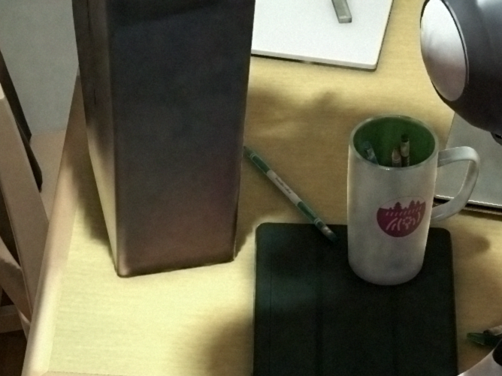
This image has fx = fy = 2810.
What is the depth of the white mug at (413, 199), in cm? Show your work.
Actual span ~ 15.8 cm
Edge pixels: (413, 118), (413, 277)
Apparent span = 277 - 118 = 159 px
Depth = focal length * actual span / apparent span = 2810 * 15.8 / 159 = 279.2 cm
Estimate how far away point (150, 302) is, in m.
2.709
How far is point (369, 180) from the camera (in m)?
2.632
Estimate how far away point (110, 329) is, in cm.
267.8
